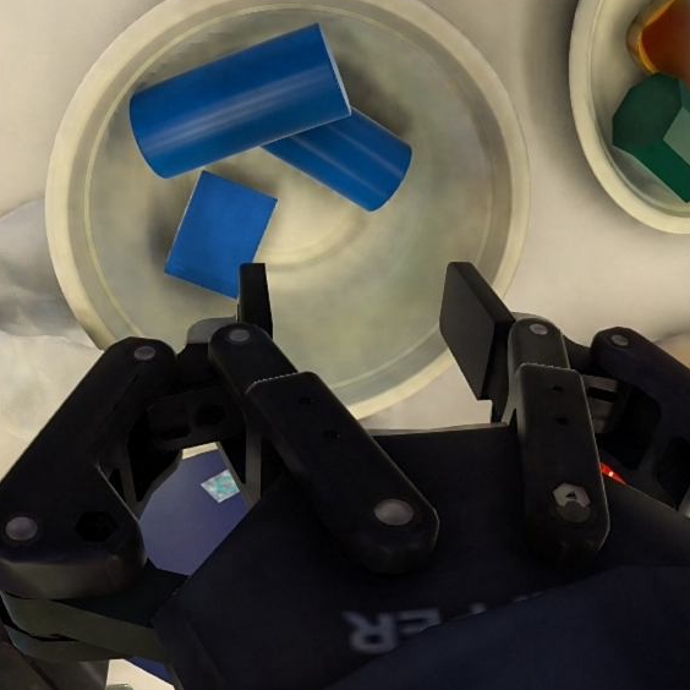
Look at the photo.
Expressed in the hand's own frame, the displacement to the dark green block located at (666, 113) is 5.1 inches right, 1.9 inches up and 1.9 inches forward.
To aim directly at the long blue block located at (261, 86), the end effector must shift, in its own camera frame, up.
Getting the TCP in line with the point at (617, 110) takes 5.0 inches right and 1.7 inches up.
